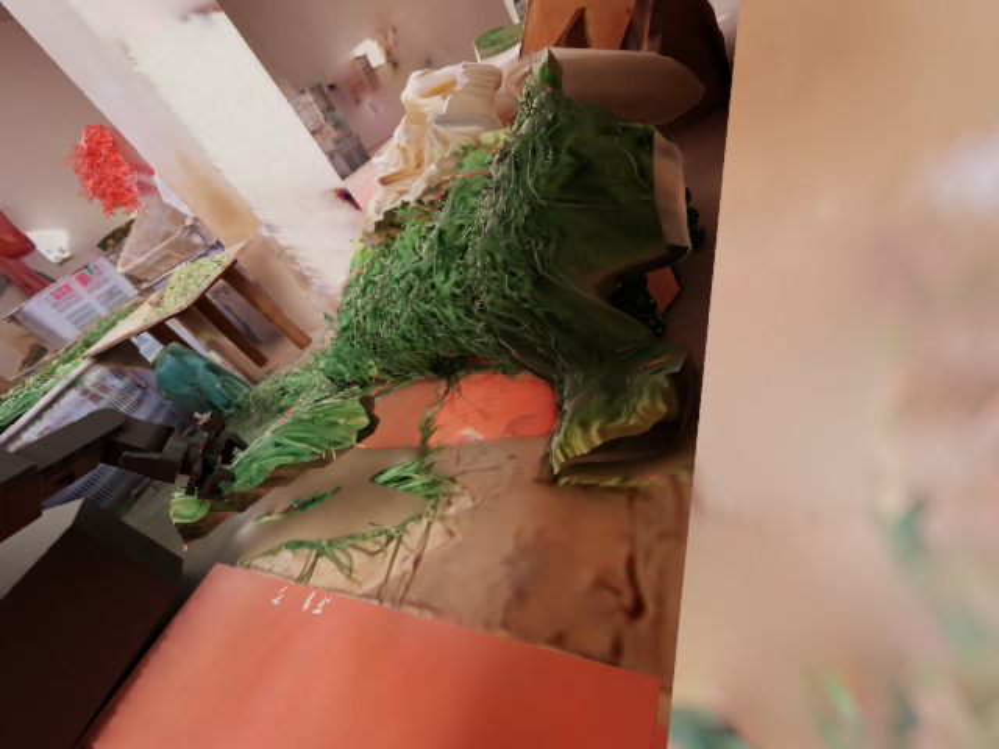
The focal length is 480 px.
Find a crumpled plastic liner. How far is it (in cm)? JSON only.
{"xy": [461, 114], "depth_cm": 100.1}
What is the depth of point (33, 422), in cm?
125.7
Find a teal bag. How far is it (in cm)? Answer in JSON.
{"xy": [174, 362], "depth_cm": 140.6}
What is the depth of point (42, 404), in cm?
126.9
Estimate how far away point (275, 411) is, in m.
1.35
